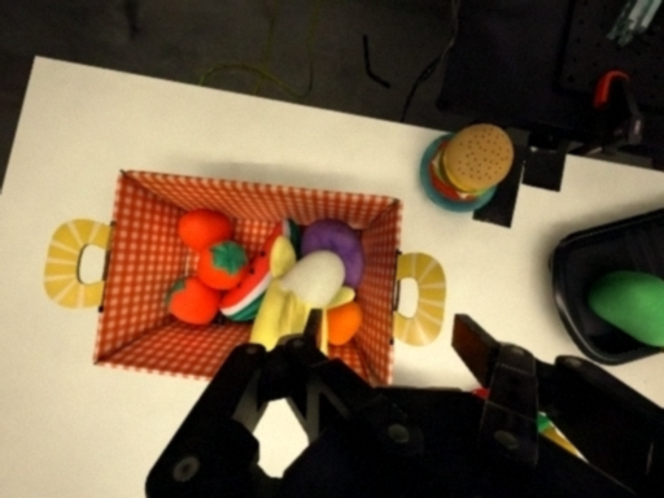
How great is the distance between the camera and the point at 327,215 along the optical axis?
28.1 centimetres

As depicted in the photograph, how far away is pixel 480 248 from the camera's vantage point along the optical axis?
12.98 inches

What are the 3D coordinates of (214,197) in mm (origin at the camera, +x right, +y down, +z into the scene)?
(-119, -52, 264)

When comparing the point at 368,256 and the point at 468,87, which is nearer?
the point at 368,256

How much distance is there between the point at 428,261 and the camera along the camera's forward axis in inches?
8.64

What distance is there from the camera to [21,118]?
1.133 feet

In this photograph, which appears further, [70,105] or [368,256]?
[70,105]

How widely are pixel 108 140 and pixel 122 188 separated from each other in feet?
0.551

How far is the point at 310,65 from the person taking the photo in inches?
44.20

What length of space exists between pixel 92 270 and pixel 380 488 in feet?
1.389

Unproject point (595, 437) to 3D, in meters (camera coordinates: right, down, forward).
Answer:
(0.088, 0.063, 0.087)

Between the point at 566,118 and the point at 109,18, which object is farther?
the point at 109,18

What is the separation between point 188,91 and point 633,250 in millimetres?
601

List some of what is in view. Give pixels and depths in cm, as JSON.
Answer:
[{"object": "red toy", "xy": [200, 227], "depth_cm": 27.6}, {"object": "toy burger", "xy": [466, 153], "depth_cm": 26.9}, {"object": "burger tomato", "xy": [445, 191], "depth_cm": 31.3}]

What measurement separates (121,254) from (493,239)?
0.412 m

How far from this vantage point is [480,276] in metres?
0.328

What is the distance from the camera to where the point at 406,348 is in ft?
1.067

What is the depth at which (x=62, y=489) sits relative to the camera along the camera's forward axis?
32.3cm
